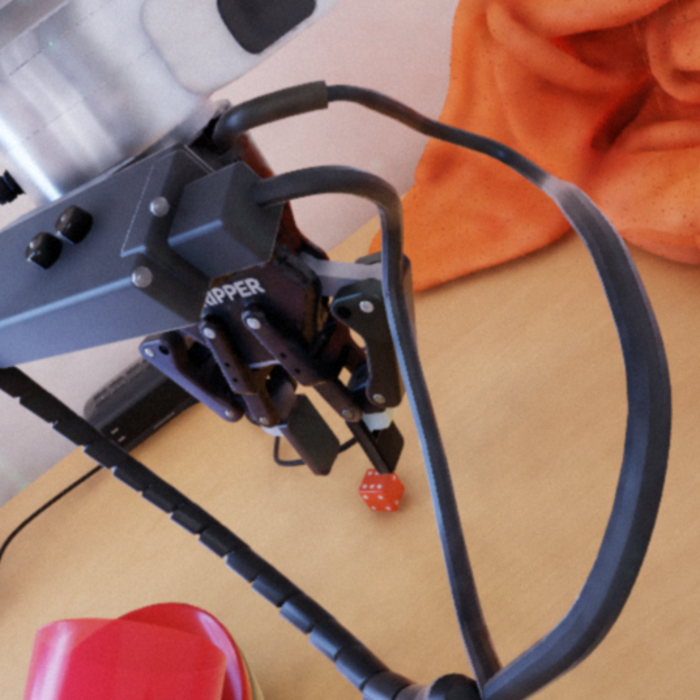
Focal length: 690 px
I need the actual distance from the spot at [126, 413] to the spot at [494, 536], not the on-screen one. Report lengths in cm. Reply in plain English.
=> Roughly 29.9 centimeters.
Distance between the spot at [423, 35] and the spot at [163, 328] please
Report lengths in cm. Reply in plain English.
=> Just about 56.0 centimeters.
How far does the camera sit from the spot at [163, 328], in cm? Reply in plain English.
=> 15.1 centimeters or so.
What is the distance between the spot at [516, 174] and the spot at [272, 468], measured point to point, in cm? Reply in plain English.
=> Approximately 25.6 centimeters.
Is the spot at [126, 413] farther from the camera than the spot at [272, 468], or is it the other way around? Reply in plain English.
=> The spot at [126, 413] is more distant.
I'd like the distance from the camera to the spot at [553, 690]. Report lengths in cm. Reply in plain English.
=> It's about 25.3 centimeters away.
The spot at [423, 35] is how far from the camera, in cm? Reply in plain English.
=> Somewhere near 62.5 centimeters.
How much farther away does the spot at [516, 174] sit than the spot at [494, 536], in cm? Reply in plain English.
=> Around 17.5 centimeters deeper.
